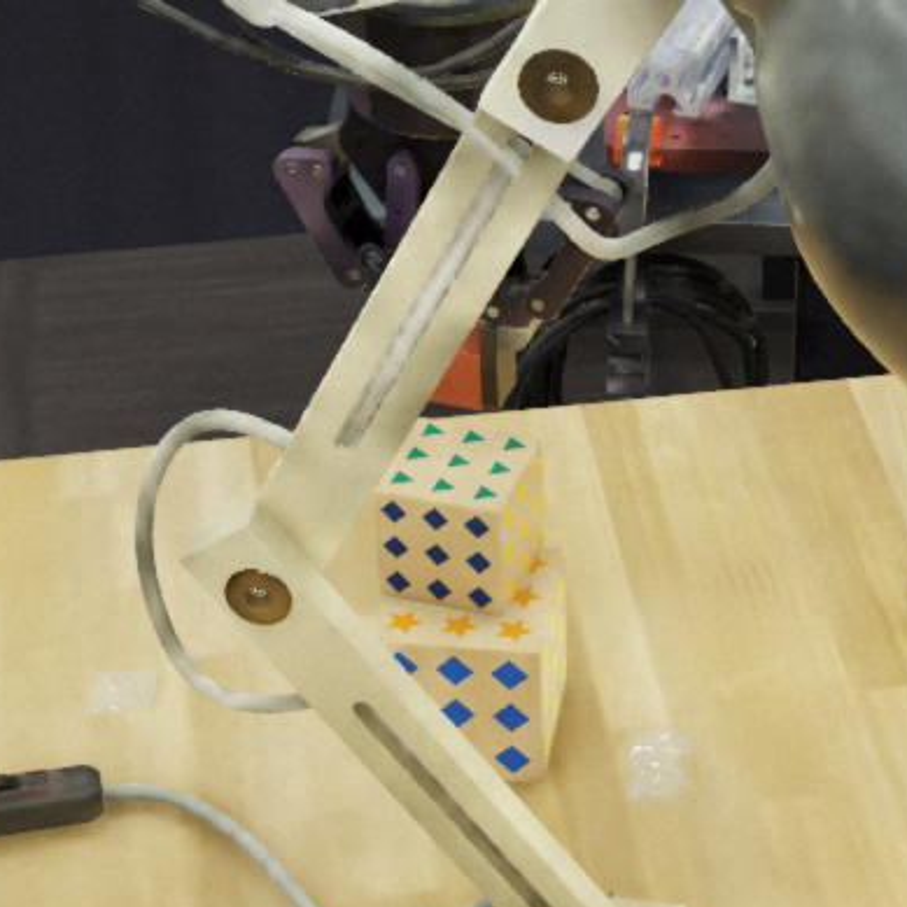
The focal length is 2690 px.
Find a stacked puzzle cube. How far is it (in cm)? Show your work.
Location: (437, 514)
Edges: (442, 605), (473, 426)
Apparent size = sqrt((473 - 442)^2 + (605 - 426)^2) = 182 px
Actual size ≈ 7.4 cm
Distance from the camera = focal length * actual size / apparent size = 2690 * 7.4 / 182 = 109.4 cm
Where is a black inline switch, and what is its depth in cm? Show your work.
Location: (75, 793)
Edges: (17, 774), (27, 831)
Apparent size = sqrt((27 - 17)^2 + (831 - 774)^2) = 58 px
Actual size ≈ 2.3 cm
Distance from the camera = focal length * actual size / apparent size = 2690 * 2.3 / 58 = 106.7 cm
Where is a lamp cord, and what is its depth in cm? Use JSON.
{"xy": [201, 807], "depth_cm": 107.5}
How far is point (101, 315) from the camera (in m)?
2.798
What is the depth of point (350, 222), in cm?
103.7
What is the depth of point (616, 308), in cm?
140.7
